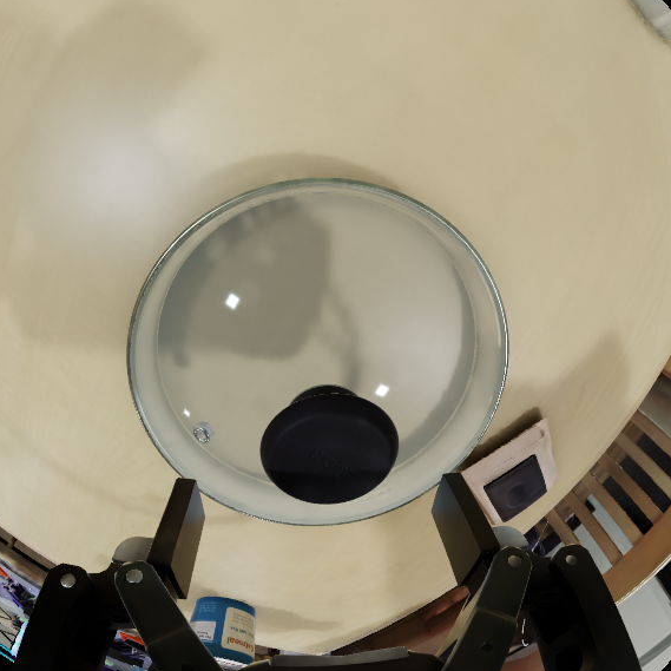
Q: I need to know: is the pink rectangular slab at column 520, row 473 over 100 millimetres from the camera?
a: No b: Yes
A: b
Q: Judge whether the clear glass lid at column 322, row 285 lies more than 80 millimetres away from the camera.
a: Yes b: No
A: a
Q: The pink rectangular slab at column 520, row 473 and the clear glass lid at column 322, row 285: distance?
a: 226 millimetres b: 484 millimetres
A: a
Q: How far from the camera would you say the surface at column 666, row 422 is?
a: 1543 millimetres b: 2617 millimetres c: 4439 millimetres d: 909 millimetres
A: d
